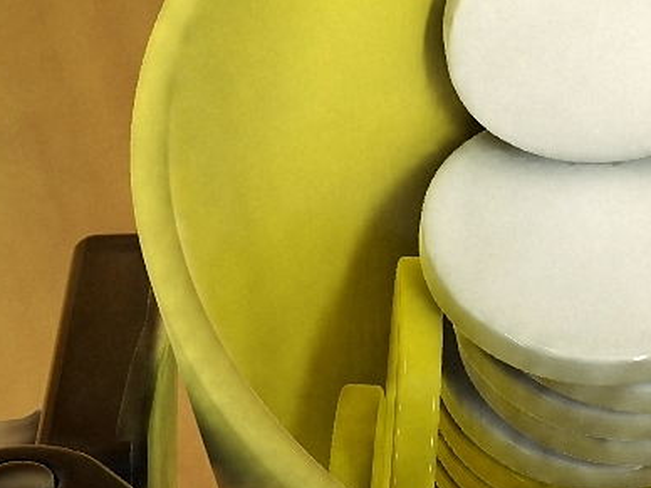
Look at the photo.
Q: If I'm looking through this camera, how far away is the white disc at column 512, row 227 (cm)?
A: ~17.1 cm
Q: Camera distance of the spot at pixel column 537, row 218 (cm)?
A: ~17.2 cm
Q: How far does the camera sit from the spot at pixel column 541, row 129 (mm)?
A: ~173 mm
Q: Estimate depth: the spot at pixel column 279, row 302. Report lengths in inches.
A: ~6.7 in
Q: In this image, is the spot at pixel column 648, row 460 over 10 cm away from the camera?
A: yes
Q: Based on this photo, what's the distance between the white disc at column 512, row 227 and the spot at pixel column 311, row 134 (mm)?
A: ~20 mm
